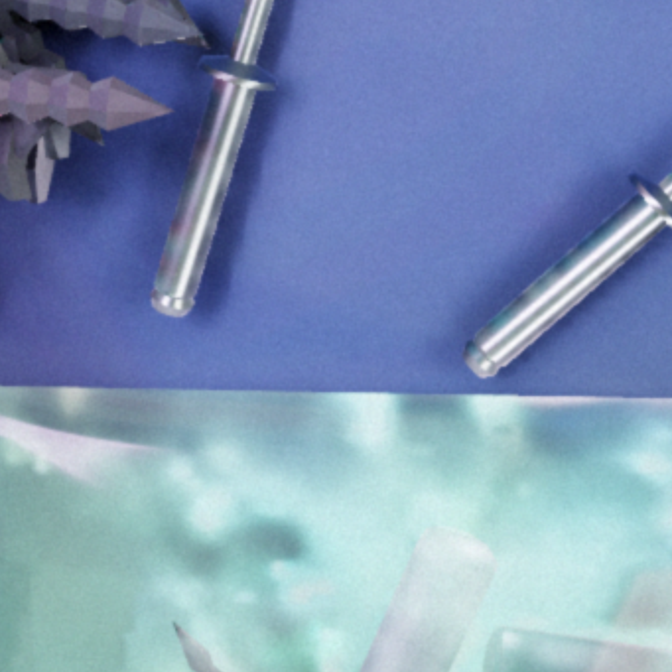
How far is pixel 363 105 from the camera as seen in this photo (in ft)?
0.341

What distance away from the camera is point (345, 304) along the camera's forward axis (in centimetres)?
11.0

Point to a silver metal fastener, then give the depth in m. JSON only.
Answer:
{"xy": [207, 164], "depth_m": 0.101}

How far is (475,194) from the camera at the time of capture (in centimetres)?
10.6

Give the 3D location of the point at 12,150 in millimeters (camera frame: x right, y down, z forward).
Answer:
(-21, -12, 95)

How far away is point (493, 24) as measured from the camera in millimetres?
102

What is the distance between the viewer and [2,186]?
0.096 meters

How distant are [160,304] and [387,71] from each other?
0.023 metres

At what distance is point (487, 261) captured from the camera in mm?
108

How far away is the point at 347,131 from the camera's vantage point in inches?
4.12

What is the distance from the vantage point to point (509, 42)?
102 mm

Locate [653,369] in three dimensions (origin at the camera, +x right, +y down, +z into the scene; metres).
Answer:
(0.024, 0.002, 0.111)
